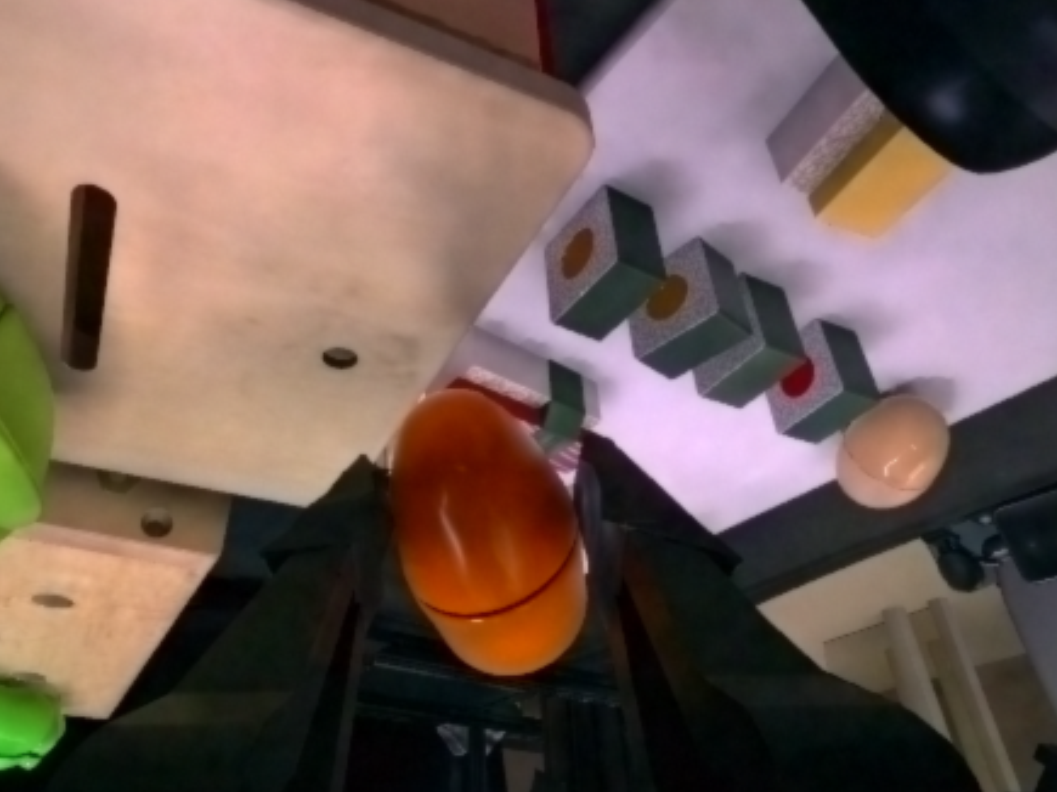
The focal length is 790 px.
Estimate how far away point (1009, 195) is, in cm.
27.4
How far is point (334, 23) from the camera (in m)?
0.112
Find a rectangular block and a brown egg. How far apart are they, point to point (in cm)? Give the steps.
Rectangular block: at (849, 108), depth ≈ 22.1 cm
Brown egg: at (892, 443), depth ≈ 34.9 cm
Gap in the image plane ≈ 13.7 cm
Depth gap = 34.9 - 22.1 = 12.8 cm
Total distance = √(gap in the image plane² + depth gap²) = √(13.7² + 12.8²) = 18.7 cm
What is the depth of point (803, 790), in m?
0.072
